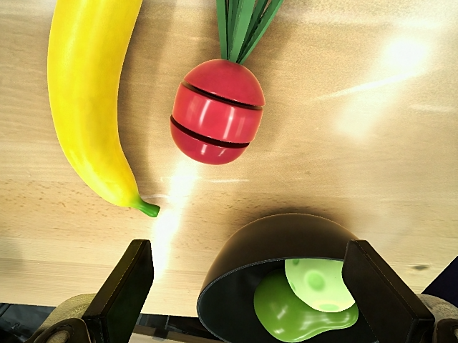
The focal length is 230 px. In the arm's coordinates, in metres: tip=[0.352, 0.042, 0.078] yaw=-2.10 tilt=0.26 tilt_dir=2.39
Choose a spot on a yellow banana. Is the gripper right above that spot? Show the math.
Yellow banana: at (89, 82)
Spot straight below the gripper: (244, 156)
Error right in the picture ≈ -0.085 m
Error up in the picture ≈ 0.064 m
Picture right, in the arm's axes = (cos(yaw), sin(yaw)) = (cos(-2.10), sin(-2.10)) = (-0.505, -0.863)
Picture up, in the arm's axes = (-sin(yaw), cos(yaw)) = (0.863, -0.505)
Move = error right × picture right + error up × picture up = -0.085 × (-0.505, -0.863) + 0.064 × (0.863, -0.505) = (0.098, 0.041) m
New position = tip + move = (0.352, 0.042) + (0.098, 0.041) = (0.450, 0.083) m
Distance to move = √(0.098² + 0.041²) = 0.106 m
Lined up (within 0.02 m)? 0.106 ≥ 0.02, so no
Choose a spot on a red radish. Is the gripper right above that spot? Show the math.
Red radish: at (216, 72)
Spot straight below the gripper: (244, 156)
Error right in the picture ≈ -0.016 m
Error up in the picture ≈ 0.071 m
Picture right, in the arm's axes = (cos(yaw), sin(yaw)) = (cos(-2.10), sin(-2.10)) = (-0.505, -0.863)
Picture up, in the arm's axes = (-sin(yaw), cos(yaw)) = (0.863, -0.505)
Move = error right × picture right + error up × picture up = -0.016 × (-0.505, -0.863) + 0.071 × (0.863, -0.505) = (0.069, -0.022) m
New position = tip + move = (0.352, 0.042) + (0.069, -0.022) = (0.421, 0.020) m
Distance to move = √(0.069² + (-0.022)²) = 0.072 m
Lined up (within 0.02 m)? 0.072 ≥ 0.02, so no
